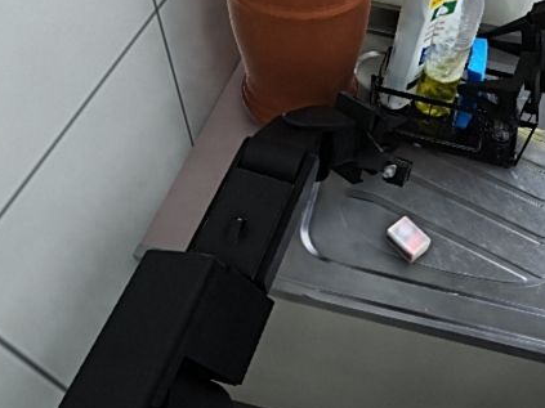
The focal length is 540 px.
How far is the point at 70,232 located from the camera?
56.8cm

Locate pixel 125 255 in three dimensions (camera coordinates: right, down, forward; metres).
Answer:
(-0.159, 0.056, 0.693)

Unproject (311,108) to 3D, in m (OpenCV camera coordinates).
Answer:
(0.055, -0.115, 0.627)

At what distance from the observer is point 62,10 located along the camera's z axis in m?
0.464

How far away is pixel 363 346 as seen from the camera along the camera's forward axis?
822 millimetres

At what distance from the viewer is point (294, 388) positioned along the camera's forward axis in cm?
113.2

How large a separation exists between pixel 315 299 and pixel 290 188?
0.188 m

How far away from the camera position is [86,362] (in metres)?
0.464

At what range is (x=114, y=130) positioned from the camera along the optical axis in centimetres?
58.9

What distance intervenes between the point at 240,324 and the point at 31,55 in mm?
268

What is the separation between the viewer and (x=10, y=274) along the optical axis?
50.4 cm

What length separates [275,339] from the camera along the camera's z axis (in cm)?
91.0

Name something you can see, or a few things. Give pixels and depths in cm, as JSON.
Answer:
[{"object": "clear detergent bottle", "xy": [450, 23], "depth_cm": 61.4}]
